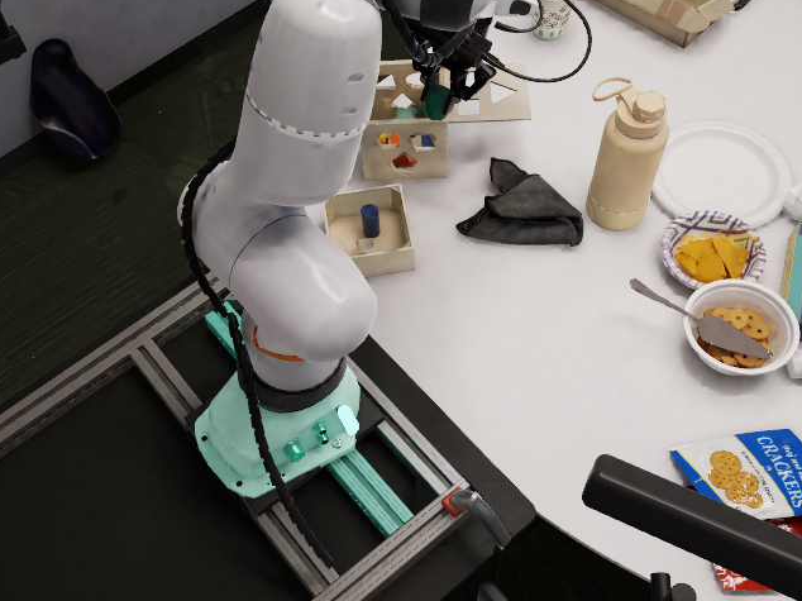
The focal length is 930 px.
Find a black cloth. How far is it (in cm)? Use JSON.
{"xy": [533, 199], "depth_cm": 148.1}
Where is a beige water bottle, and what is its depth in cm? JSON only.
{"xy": [628, 182], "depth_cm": 137.9}
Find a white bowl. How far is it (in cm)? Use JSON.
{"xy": [782, 328], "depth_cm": 131.9}
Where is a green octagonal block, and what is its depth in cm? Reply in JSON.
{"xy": [433, 104], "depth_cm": 138.3}
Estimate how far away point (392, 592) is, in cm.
112.9
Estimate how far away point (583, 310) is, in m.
1.42
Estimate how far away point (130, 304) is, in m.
2.40
